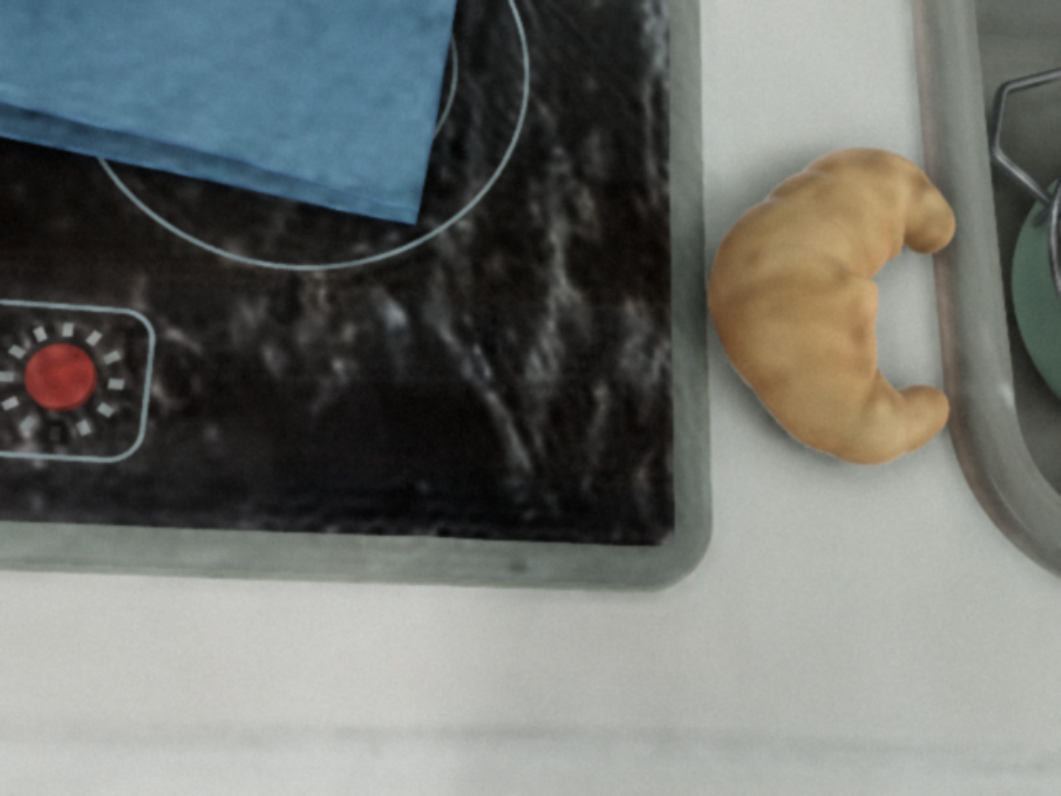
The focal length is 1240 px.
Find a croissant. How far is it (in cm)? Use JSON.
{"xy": [804, 229], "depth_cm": 23.4}
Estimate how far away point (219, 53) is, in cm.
23.7
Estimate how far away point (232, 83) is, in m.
0.236
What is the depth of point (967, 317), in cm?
25.2
